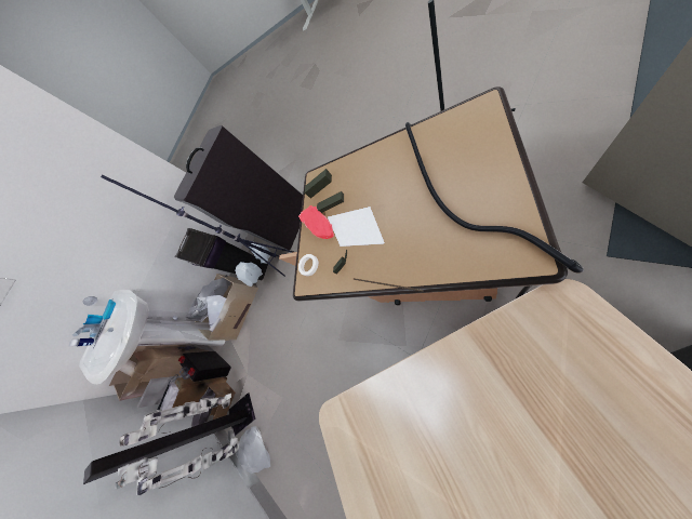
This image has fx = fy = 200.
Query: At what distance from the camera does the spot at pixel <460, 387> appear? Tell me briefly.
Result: 382mm from the camera.
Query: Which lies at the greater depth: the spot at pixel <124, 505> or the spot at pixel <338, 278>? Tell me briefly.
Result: The farther one is the spot at pixel <124, 505>.
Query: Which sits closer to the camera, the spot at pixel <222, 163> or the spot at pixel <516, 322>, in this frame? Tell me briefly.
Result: The spot at pixel <516, 322>, I think.
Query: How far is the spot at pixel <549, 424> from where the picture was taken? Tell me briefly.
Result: Maybe 316mm.
